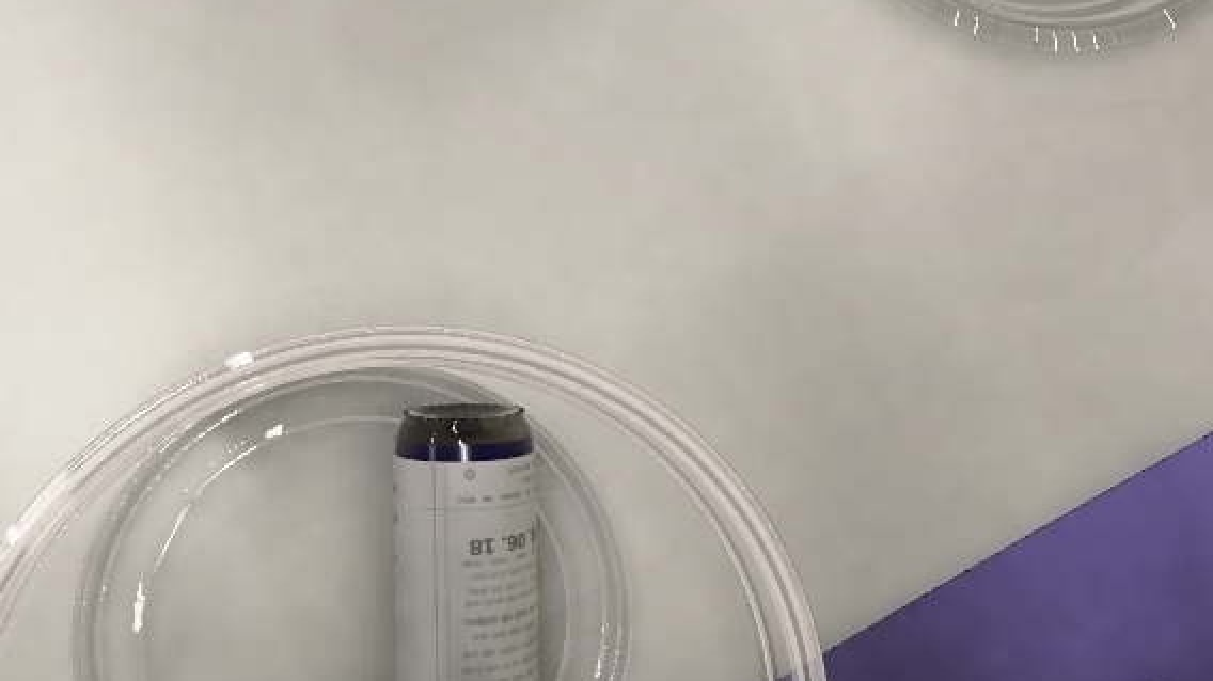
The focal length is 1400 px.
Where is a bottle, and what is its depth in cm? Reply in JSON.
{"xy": [443, 460], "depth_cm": 22.6}
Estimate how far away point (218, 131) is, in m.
0.241
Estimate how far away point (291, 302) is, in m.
0.244
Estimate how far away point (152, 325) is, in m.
0.239
